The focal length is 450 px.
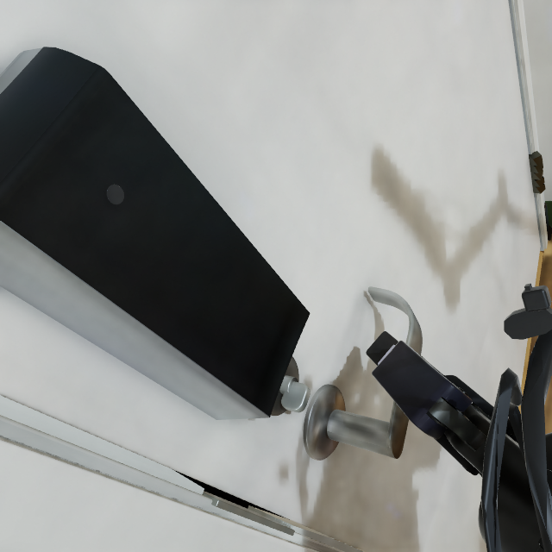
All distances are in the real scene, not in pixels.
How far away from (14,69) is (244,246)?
0.352 feet

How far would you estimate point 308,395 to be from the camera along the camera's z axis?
27.6 cm

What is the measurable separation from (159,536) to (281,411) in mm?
108

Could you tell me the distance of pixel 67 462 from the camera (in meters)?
0.169

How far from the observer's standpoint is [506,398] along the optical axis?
132 mm

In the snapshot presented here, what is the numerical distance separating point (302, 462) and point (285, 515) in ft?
0.115

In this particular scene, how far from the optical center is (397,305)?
0.369 m

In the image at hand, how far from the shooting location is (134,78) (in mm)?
197

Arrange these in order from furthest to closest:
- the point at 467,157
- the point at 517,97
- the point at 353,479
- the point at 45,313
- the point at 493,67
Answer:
the point at 517,97, the point at 493,67, the point at 467,157, the point at 353,479, the point at 45,313

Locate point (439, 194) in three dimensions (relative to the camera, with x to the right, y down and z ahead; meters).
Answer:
(0.196, -0.098, 0.542)

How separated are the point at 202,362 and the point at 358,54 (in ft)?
0.957

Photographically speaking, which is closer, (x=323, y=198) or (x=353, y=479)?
(x=323, y=198)

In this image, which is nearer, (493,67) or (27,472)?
(27,472)

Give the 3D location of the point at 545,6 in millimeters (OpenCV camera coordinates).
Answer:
(529, -529, 887)

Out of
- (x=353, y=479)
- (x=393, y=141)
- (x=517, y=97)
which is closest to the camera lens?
(x=353, y=479)

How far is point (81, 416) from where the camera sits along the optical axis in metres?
0.183

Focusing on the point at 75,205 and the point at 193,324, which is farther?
the point at 193,324

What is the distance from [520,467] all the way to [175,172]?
0.196 meters

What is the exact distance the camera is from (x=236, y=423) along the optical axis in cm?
26.1

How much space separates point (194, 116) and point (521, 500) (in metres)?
0.231

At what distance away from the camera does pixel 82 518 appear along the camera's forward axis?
0.171 meters

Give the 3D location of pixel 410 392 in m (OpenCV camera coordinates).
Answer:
(0.068, 0.059, 0.230)

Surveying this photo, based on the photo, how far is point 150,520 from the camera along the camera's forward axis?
19.7 cm
